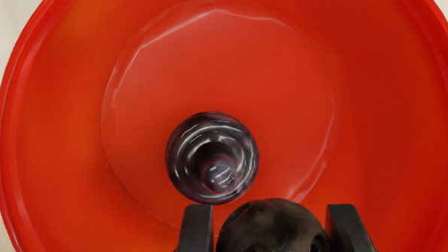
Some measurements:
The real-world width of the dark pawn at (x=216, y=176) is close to 0.036 m.
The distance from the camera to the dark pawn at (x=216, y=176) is 0.214 m.
